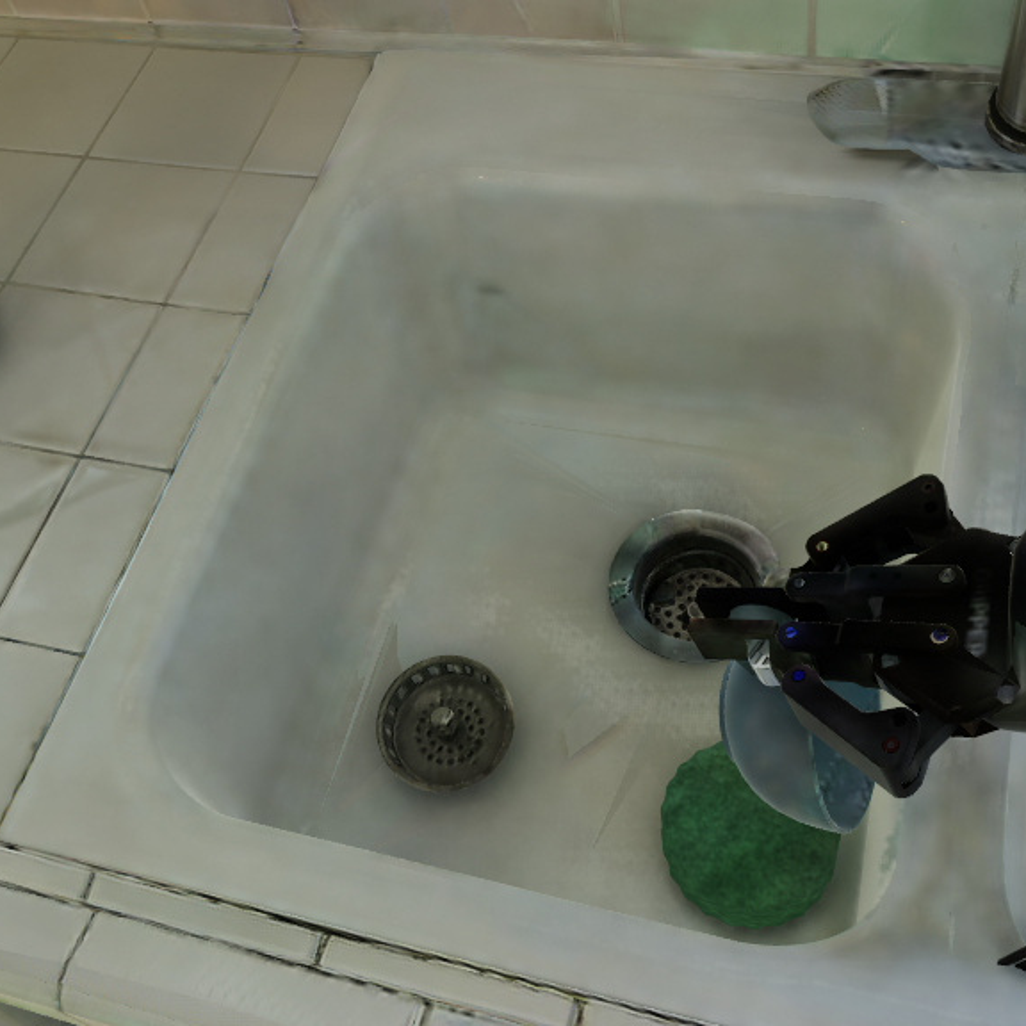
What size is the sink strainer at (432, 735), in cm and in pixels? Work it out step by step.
Physical size ≈ 8.3 cm
Edge pixels: (395, 773), (495, 674)
Apparent size = √((495 - 395)² + (773 - 674)²) = 141 px
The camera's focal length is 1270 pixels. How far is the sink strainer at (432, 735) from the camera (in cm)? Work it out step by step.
Depth = focal length · physical size / apparent size = 1270 · 8.3 / 141 = 74.8 cm
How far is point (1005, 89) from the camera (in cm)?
68.4
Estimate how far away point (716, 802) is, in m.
0.699
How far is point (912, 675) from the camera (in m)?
0.461
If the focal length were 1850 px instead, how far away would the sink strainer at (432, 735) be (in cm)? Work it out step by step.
Depth = focal length · physical size / apparent size = 1850 · 8.3 / 141 = 108.9 cm
